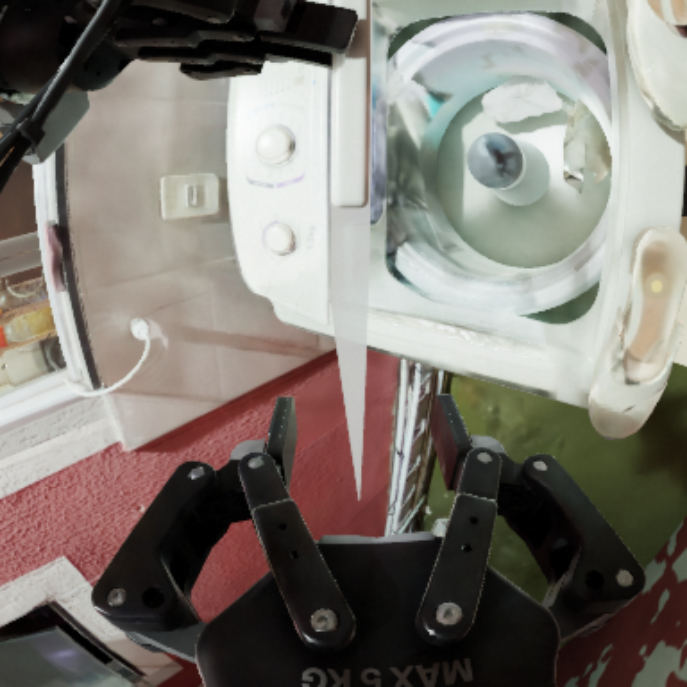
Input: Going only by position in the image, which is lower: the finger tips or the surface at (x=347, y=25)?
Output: In the image, the finger tips appear lower than the surface at (x=347, y=25).
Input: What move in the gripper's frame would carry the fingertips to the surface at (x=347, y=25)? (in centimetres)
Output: The hand-frame displacement from the fingertips to the surface at (x=347, y=25) is 0.7 cm to the left, 16.4 cm up and 2.1 cm forward.
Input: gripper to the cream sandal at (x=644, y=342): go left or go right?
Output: To bring the tool in line with the cream sandal at (x=644, y=342), nudge it right.
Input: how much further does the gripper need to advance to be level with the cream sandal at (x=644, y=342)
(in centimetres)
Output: The approach-axis offset between the TCP and the cream sandal at (x=644, y=342) is 14.4 cm.
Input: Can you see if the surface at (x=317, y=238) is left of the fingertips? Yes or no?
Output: yes
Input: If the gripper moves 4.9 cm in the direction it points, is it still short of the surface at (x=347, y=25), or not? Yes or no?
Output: no
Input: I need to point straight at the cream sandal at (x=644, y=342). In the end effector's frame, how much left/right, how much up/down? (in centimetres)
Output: The alignment correction needed for the cream sandal at (x=644, y=342) in the end effector's frame is 32.4 cm to the right and 3.4 cm down.
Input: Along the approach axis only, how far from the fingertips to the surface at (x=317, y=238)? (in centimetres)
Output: For the fingertips to be even with the surface at (x=317, y=238), the arm must advance 41.6 cm.
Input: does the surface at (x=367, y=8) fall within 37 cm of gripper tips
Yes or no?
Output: yes
